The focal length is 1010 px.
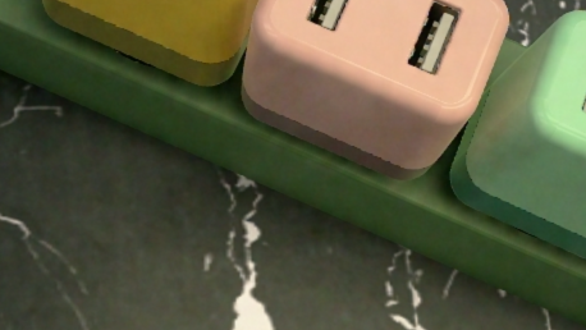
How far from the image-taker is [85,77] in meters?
0.217

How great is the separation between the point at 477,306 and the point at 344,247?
34 millimetres

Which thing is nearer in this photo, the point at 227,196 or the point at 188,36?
the point at 188,36

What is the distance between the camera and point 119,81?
0.211 m

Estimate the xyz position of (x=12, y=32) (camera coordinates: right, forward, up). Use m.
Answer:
(-0.058, 0.211, 0.027)

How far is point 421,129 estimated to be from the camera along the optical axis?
170 millimetres

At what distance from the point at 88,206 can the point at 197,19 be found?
0.220 feet

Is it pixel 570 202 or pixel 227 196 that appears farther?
pixel 227 196

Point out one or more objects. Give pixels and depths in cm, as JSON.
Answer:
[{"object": "green block", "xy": [564, 169], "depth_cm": 17.0}, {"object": "pink block", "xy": [375, 85], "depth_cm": 16.3}]

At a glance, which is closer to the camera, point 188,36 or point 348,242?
point 188,36

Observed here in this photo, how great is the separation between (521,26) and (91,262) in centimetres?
12.2

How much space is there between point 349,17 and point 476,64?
2.2 centimetres

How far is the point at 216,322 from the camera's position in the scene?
22.3 centimetres

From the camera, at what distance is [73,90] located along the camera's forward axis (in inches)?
8.92

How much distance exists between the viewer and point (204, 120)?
0.213 meters

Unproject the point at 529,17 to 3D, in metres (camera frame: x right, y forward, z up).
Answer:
(0.061, 0.258, 0.038)

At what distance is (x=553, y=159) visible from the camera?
0.554 feet

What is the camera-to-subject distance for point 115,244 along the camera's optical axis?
0.226 metres
